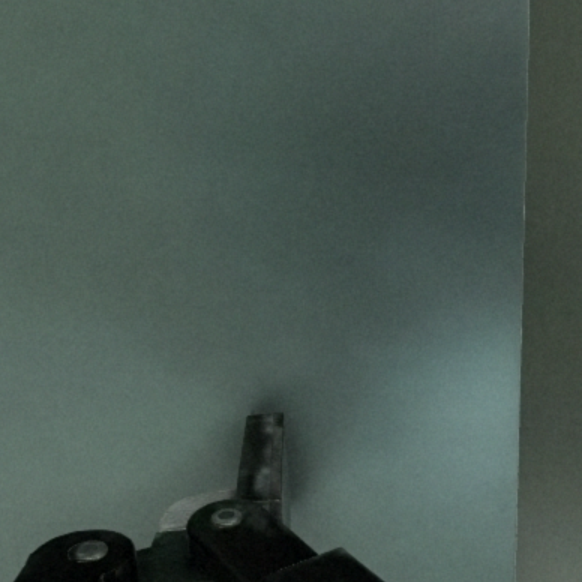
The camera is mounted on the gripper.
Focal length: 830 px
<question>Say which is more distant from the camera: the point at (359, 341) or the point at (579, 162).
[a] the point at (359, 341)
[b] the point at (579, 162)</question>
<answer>b</answer>
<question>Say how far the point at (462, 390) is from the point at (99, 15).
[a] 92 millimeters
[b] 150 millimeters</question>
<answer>a</answer>
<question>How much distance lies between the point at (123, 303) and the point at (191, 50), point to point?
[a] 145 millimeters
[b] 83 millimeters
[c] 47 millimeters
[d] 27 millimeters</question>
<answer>c</answer>
